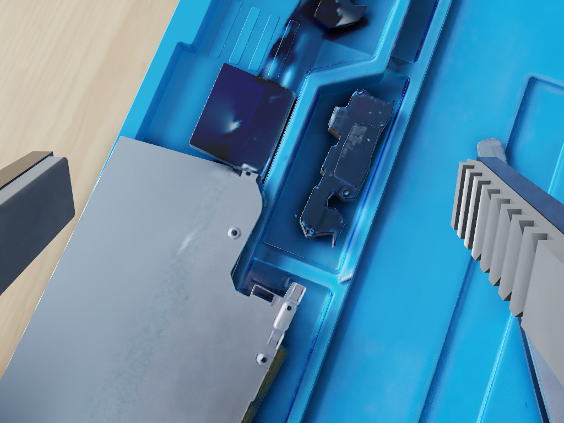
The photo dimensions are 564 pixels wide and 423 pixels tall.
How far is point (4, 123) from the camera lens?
0.659ft

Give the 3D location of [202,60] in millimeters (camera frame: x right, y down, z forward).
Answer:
(-29, -55, 198)

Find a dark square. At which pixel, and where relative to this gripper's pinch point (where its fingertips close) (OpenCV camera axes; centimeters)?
(237,117), offset (-1.2, -2.8, 9.0)

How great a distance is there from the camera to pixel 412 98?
196 millimetres

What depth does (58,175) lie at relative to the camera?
92 millimetres

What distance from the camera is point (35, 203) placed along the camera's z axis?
3.31 inches

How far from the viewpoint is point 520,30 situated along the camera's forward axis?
0.669ft

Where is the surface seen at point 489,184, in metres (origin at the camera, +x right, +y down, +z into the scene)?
(0.032, -0.004, 0.084)

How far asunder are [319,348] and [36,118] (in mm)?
132

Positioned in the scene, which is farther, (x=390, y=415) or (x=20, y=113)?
(x=20, y=113)

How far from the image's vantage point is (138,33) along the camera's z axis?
0.679 feet

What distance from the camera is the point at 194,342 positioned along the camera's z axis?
173 millimetres

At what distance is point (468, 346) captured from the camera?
185 millimetres

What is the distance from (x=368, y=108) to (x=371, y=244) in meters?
0.05

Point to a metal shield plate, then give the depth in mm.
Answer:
[108,358], 172 mm

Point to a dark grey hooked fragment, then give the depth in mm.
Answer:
(335, 9), 198 mm

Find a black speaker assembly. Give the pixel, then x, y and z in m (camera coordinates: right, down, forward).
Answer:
(350, 152), at (0.023, -0.020, 0.186)

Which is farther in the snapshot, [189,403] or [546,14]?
[546,14]

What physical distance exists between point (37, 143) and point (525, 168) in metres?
0.18

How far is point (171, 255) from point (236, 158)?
39 mm

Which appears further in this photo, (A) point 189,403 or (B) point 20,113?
(B) point 20,113
